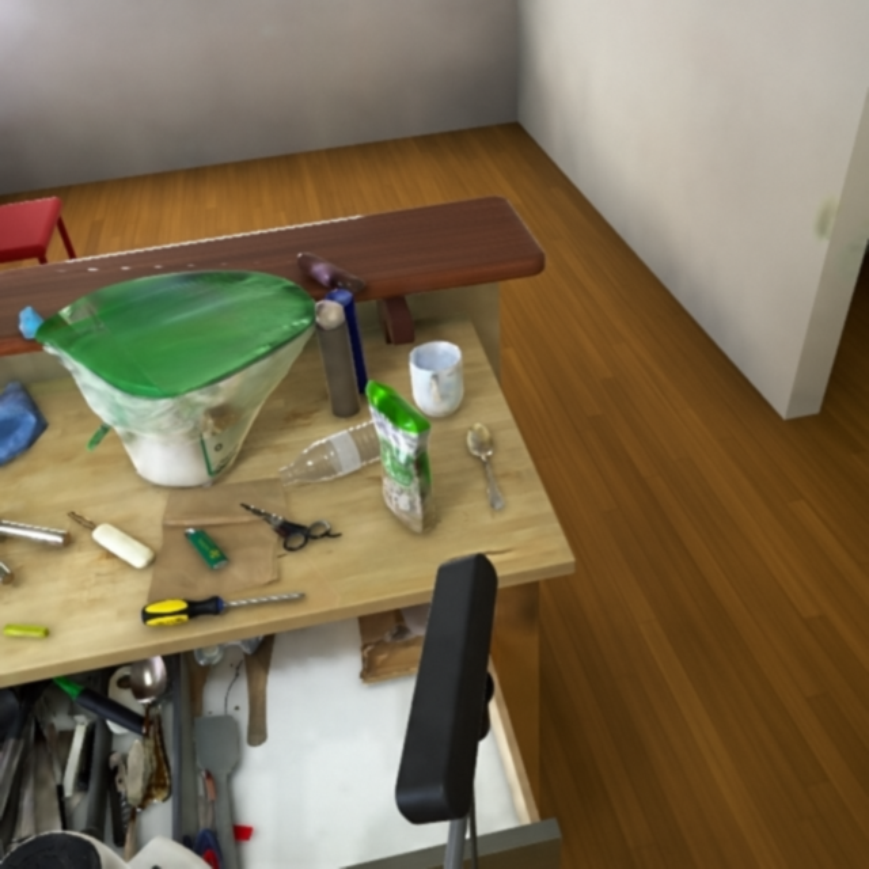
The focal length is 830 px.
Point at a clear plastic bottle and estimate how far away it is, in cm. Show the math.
Pixel: (341, 456)
Edge pixels: (322, 438), (337, 476)
Apparent size = √((337 − 322)² + (476 − 438)²) = 41 px
Actual size ≈ 5.8 cm
Depth = focal length × actual size / apparent size = 830 × 5.8 / 41 = 117.4 cm
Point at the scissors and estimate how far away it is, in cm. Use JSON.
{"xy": [279, 526], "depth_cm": 114.2}
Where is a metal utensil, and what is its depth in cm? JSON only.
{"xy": [159, 790], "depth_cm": 105.2}
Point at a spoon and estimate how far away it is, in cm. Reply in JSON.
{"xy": [477, 433], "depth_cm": 125.1}
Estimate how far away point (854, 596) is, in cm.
209.7
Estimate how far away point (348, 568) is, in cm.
108.0
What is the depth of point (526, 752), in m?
1.373
